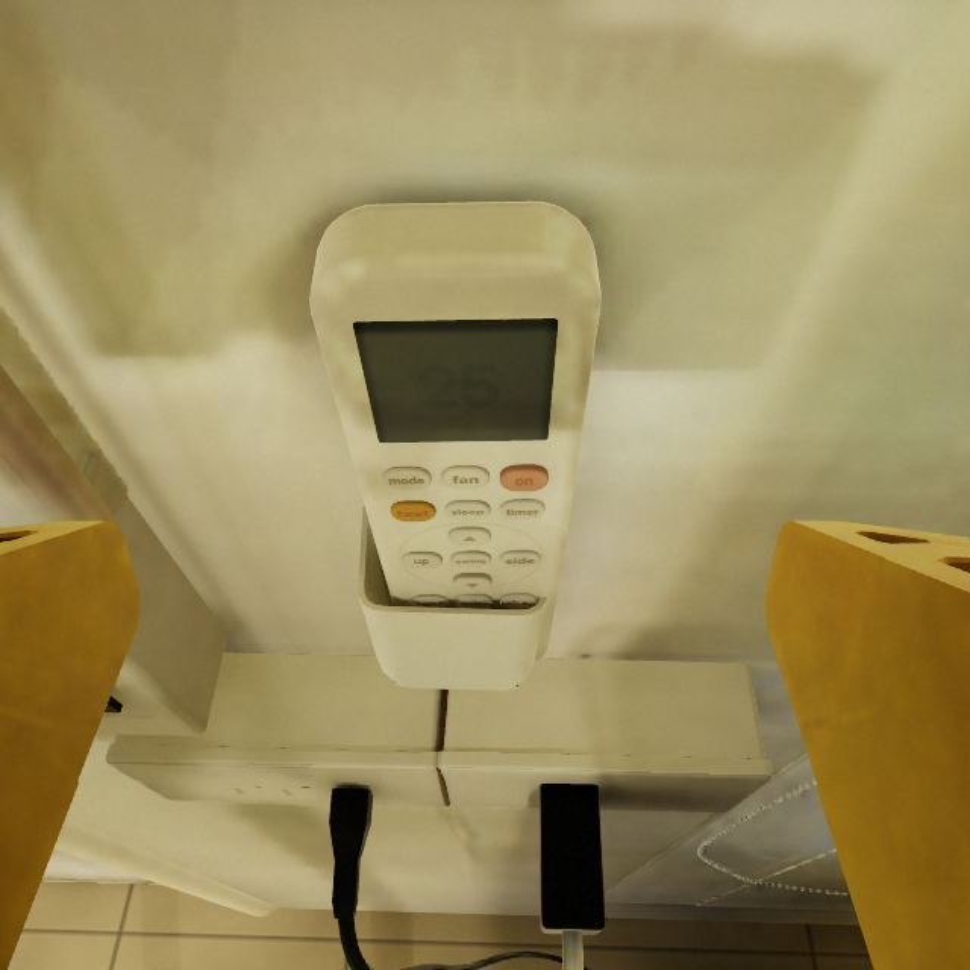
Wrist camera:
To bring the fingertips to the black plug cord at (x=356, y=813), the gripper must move 4.5 centimetres left, 20.4 centimetres down and 12.4 centimetres forward.
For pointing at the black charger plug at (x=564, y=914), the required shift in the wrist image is down.
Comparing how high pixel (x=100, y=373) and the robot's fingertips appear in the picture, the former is higher.
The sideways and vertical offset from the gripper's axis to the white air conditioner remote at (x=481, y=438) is 0.4 centimetres right and 1.1 centimetres down.
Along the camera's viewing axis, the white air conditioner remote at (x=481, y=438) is 14.7 centimetres out.
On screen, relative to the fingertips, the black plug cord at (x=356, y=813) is lower.
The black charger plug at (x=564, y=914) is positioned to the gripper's right.
